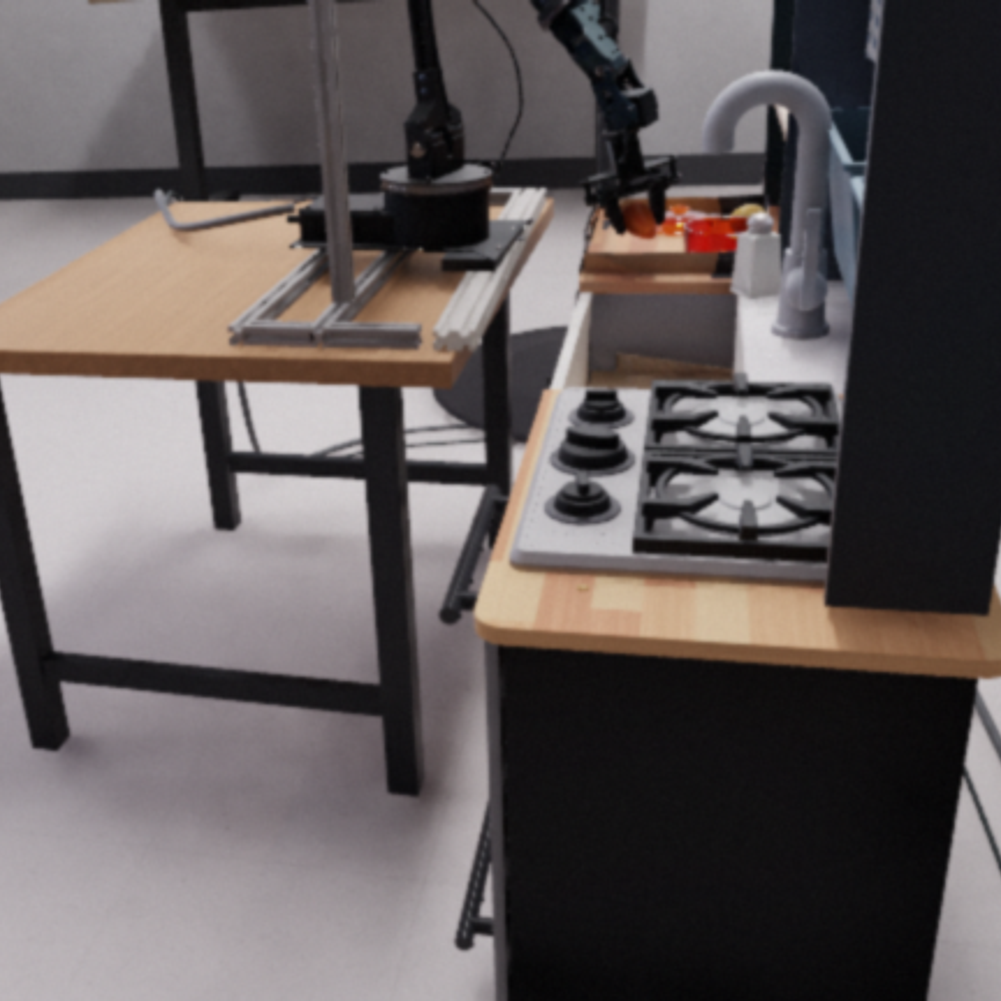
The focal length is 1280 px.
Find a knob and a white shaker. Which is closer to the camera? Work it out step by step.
Knob: pixel (612, 450), depth ≈ 88.4 cm
White shaker: pixel (758, 251), depth ≈ 123.4 cm
Comparison: 88.4 < 123.4
Answer: knob
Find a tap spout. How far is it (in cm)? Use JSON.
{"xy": [809, 172], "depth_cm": 108.4}
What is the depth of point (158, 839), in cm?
139.9
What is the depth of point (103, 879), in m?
1.348
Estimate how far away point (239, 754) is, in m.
1.530
